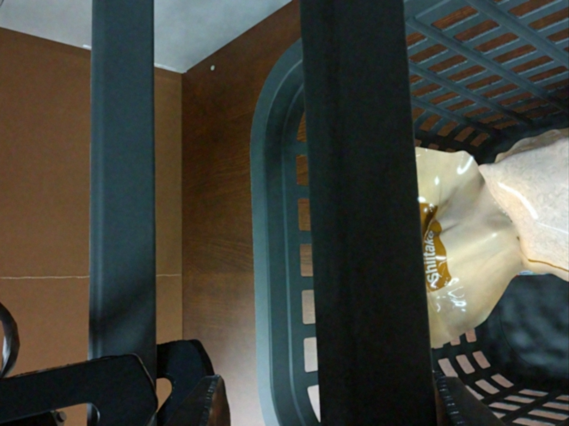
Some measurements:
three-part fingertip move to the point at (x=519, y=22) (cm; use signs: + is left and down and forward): (-12, -5, 26)
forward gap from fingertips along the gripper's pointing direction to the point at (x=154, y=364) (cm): 5
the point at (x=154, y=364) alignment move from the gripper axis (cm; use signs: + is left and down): (5, 4)
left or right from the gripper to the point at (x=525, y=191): right
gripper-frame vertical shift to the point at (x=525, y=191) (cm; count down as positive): 4
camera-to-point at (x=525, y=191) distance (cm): 31
